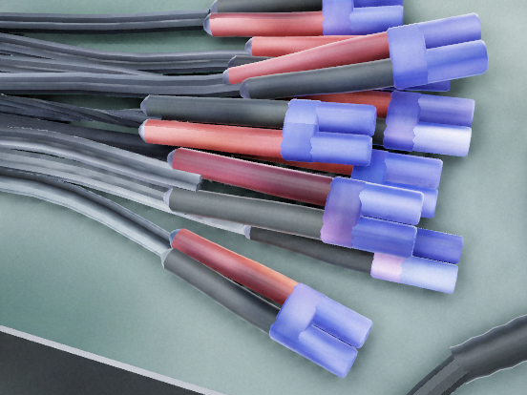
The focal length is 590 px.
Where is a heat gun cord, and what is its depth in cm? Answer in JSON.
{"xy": [445, 379], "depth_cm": 14.2}
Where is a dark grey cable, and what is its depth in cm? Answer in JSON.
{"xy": [137, 116], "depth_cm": 17.4}
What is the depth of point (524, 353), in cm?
14.0
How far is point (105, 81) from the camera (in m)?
0.184
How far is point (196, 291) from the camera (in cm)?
17.2
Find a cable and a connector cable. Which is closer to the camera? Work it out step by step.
Cable: at (33, 47), depth ≈ 19.8 cm
Connector cable: at (372, 56), depth ≈ 16.7 cm
Depths: 16.7 < 19.8
Closer: connector cable
